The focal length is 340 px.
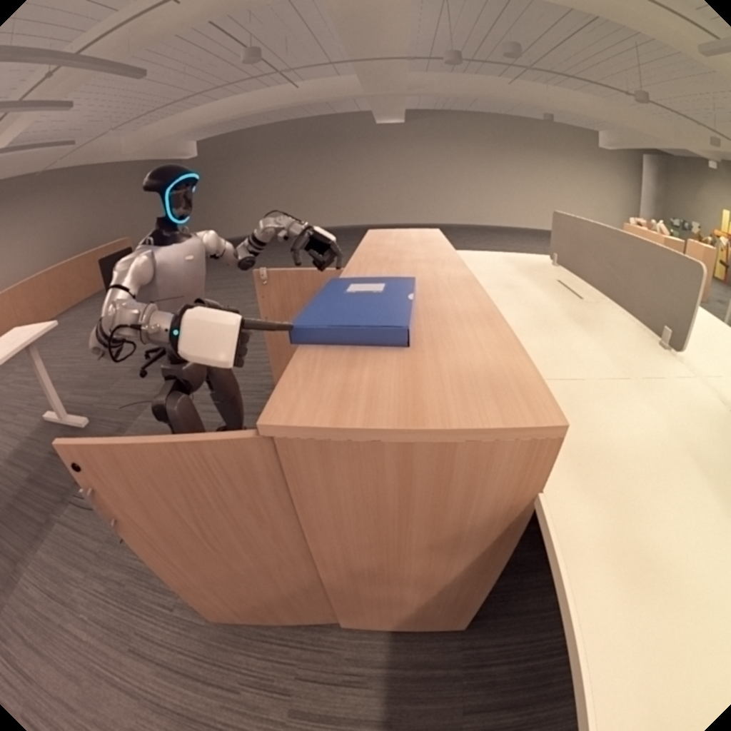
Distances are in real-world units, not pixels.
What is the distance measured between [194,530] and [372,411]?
0.439 metres

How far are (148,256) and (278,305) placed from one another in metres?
0.741

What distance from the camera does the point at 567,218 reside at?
1.451 metres

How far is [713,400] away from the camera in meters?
0.572

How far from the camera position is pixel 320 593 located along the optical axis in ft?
2.398

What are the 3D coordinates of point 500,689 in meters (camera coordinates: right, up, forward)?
(0.398, -0.959, 0.634)

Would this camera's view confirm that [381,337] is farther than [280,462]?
Yes

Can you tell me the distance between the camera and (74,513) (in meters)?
1.189

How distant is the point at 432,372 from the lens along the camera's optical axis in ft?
1.725

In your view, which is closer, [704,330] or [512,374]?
[512,374]

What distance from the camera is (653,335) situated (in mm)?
903

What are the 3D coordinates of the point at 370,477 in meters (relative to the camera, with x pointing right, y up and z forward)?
(0.008, -0.159, 0.469)

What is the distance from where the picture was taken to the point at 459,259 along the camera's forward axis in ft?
3.884

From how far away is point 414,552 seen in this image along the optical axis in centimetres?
57.2

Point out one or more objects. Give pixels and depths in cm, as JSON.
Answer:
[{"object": "blue folder", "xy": [335, 323], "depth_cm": 60.9}]

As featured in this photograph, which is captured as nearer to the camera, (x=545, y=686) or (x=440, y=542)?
(x=440, y=542)

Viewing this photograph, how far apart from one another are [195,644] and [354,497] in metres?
0.963

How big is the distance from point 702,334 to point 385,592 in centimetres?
147.4
